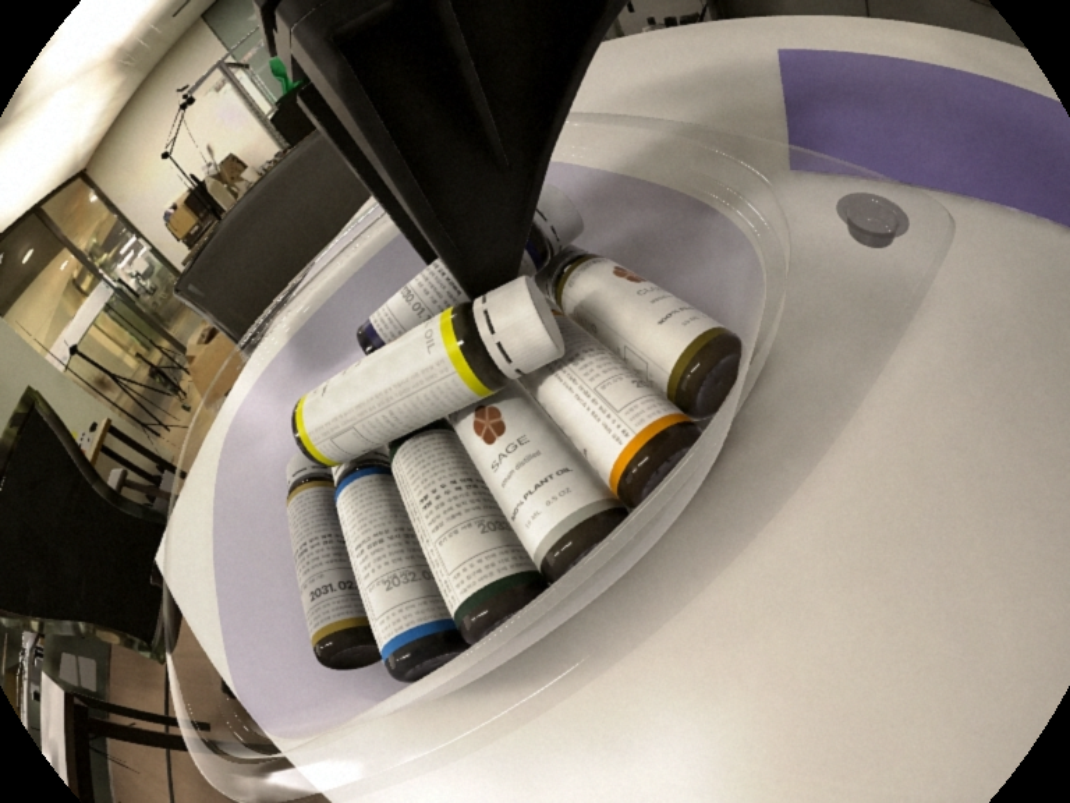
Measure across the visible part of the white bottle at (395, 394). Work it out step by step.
True size ≈ 2.3 cm
Edge pixels: (374, 351), (413, 430)
Size in pixels = √((413 − 374)² + (430 − 351)²) = 88 px
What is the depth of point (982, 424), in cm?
6.6
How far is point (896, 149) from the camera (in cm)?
12.4
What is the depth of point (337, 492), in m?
0.115
